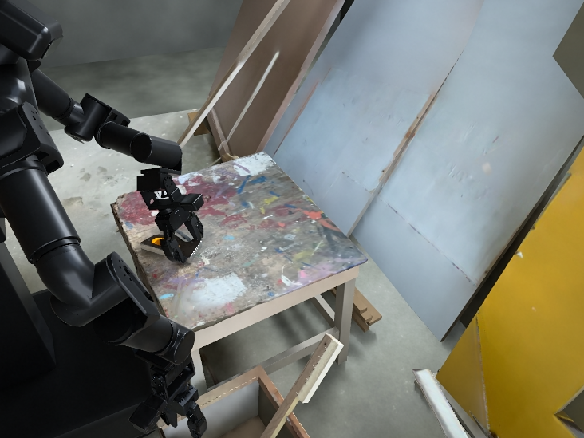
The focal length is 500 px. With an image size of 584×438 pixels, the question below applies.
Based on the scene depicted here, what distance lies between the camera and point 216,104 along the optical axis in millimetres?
2734

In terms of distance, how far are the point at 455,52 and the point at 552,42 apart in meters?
0.37

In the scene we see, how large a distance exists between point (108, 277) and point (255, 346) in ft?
3.58

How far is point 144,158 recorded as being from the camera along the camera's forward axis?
51.35 inches

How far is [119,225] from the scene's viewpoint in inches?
63.43

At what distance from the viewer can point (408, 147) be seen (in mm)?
2055

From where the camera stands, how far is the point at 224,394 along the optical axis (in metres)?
1.34

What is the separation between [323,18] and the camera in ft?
6.66

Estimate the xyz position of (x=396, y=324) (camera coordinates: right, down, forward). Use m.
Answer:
(0.401, 0.402, 1.908)

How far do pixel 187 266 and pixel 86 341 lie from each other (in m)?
0.41

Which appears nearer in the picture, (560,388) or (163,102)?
(560,388)

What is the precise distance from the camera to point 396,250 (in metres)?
2.06

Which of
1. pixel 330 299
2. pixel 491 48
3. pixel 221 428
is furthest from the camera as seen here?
pixel 330 299

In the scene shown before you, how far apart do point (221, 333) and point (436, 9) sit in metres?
1.48

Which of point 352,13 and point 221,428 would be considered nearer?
point 221,428

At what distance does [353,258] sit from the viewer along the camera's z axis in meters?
1.45

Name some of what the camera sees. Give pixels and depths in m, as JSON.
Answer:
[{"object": "long brown wooden strip", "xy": [320, 370], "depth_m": 1.254}]

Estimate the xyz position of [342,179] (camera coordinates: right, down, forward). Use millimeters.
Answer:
(228, -176, 2251)
